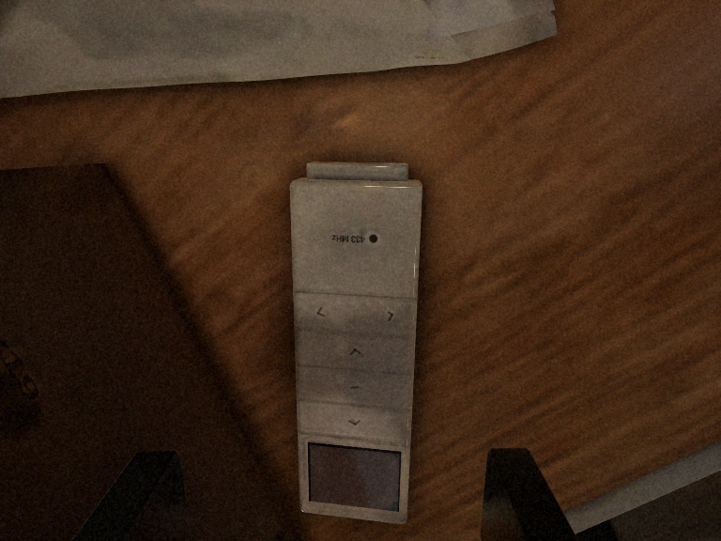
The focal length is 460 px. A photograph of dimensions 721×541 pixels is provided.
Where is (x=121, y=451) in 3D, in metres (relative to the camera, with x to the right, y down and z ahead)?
(-0.067, 0.051, 0.130)

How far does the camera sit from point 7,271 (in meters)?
0.118

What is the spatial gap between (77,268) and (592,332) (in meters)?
0.169

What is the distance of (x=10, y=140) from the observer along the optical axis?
0.174 m

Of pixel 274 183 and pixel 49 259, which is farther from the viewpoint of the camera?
pixel 274 183

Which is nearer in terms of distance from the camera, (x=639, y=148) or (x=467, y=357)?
(x=639, y=148)

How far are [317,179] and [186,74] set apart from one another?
5.2cm

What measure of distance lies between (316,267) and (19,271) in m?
0.081

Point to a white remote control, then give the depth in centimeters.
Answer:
[368, 474], 17.3 centimeters

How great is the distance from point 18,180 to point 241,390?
106mm

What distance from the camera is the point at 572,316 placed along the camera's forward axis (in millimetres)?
162

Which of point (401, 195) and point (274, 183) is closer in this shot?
point (401, 195)

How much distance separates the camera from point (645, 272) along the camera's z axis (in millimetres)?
154

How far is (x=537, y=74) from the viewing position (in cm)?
14.3

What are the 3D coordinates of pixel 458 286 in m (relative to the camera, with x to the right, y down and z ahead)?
(0.035, 0.006, 0.165)

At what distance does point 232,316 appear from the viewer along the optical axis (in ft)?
0.593

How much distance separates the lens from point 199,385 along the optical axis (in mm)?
176

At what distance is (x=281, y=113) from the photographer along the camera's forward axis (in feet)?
0.516
